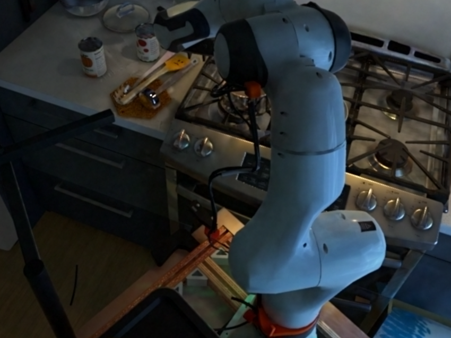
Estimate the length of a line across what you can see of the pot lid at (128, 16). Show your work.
Physical size ≈ 17.5 cm
Edge pixels: (102, 22), (149, 13)
Size in the image = √((149 − 102)² + (22 − 13)²) = 48 px
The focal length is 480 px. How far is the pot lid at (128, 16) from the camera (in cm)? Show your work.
Depth = focal length × physical size ÷ size in the image = 480 × 17.5 ÷ 48 = 175.0 cm
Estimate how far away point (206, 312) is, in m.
1.078
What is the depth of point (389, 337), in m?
1.565
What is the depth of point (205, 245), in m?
1.153
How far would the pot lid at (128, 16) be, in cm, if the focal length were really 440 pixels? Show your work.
Depth = focal length × physical size ÷ size in the image = 440 × 17.5 ÷ 48 = 160.4 cm
